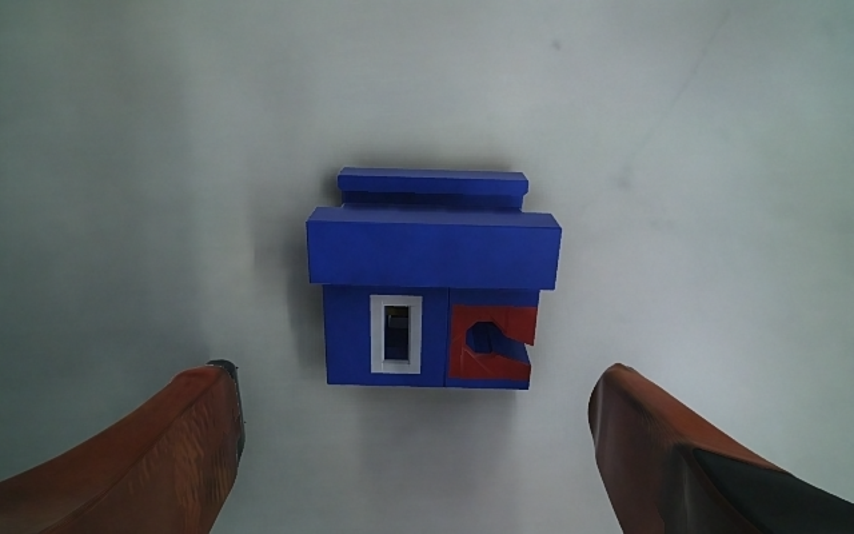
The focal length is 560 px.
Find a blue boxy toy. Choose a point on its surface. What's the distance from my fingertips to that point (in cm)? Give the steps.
Where the fingertips would meet: pixel (417, 399), depth ≈ 12.1 cm
Blue boxy toy: pixel (465, 258), depth ≈ 11.1 cm
Forward = object depth - fingertip depth = 11.1 - 12.1 = -1.0 cm
Right of the fingertips ≈ 1.0 cm
Down from the fingertips ≈ -3.1 cm
Straight-line distance = √(forward² + right² + down²) = √((-1.0)² + 1.0² + (-3.1)²) = 3.4 cm
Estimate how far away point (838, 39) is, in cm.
16.0
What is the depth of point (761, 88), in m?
0.16
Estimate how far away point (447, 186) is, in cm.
14.6
